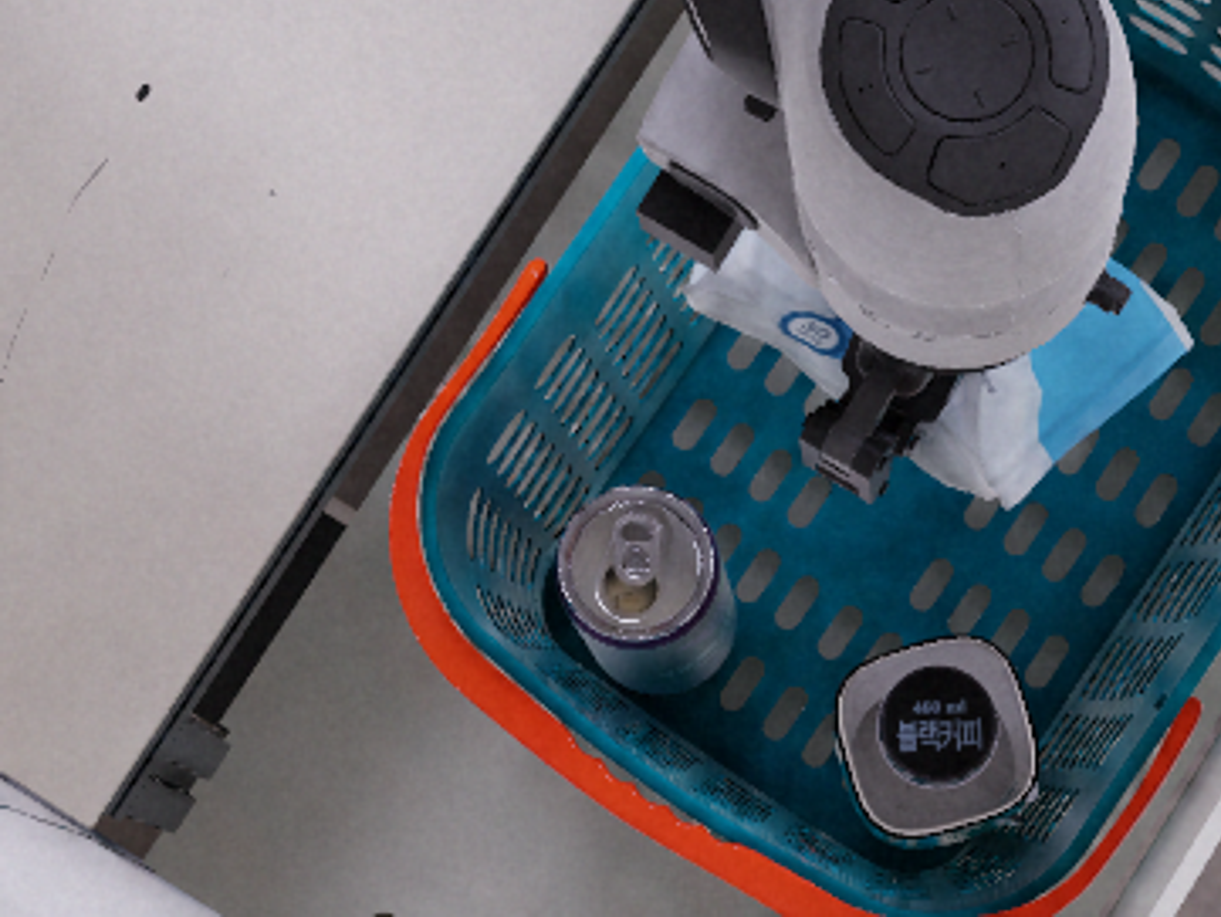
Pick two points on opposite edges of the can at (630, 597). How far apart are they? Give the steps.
Actual size ≈ 5.5 cm
Edge pixels: (575, 625), (720, 553)
Size in pixels = √((720 - 575)² + (625 - 553)²) = 162 px
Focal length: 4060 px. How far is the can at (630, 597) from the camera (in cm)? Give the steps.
Distance = focal length × actual size / size in pixels = 4060 × 5.5 / 162 = 137.8 cm
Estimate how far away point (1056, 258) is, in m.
1.010
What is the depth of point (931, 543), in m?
1.530
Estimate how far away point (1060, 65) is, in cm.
95.8
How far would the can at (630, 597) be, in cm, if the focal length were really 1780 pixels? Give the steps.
Distance = focal length × actual size / size in pixels = 1780 × 5.5 / 162 = 60.4 cm
